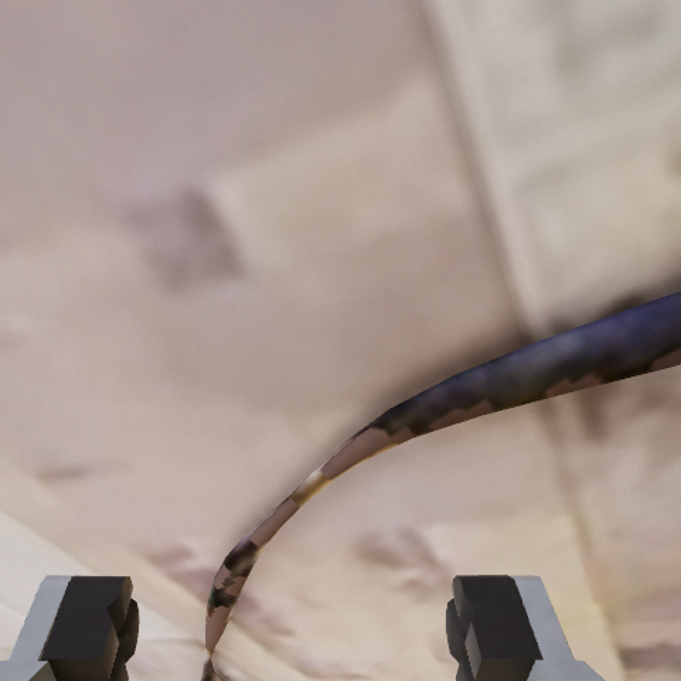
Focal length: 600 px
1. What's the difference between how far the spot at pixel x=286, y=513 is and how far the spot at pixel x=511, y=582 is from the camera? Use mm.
62 millimetres
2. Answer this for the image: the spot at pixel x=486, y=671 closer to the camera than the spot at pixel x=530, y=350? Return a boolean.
true
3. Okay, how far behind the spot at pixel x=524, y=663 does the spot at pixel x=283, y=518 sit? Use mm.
76 millimetres
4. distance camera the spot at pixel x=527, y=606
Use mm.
101 millimetres
